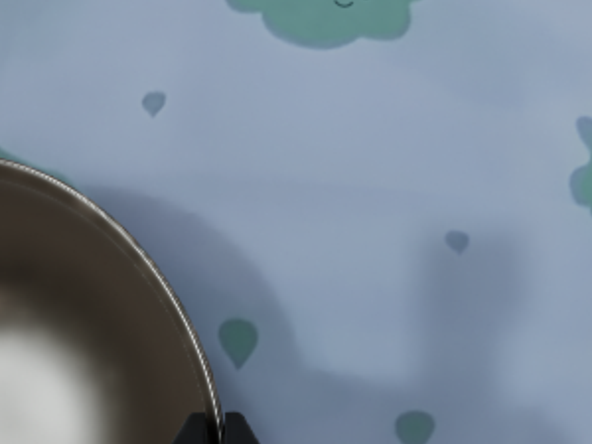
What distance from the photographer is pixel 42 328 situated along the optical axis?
146mm

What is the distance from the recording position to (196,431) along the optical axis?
0.088 m

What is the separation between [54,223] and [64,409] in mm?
56

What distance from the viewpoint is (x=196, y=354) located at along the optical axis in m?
0.098

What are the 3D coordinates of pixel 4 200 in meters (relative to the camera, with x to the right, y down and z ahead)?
(-0.072, -0.007, 0.125)

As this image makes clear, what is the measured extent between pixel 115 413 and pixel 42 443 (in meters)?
0.026

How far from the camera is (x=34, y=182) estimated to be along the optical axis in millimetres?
103

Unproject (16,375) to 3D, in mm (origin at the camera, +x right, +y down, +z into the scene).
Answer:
(-82, 44, 145)

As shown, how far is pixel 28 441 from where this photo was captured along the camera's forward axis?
0.463 feet

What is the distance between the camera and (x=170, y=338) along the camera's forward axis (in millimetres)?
131

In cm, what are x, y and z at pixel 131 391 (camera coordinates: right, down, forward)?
(-4.5, 4.6, 14.2)

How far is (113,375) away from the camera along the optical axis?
0.144 m

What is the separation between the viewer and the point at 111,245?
4.95 inches

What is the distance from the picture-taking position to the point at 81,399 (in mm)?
144
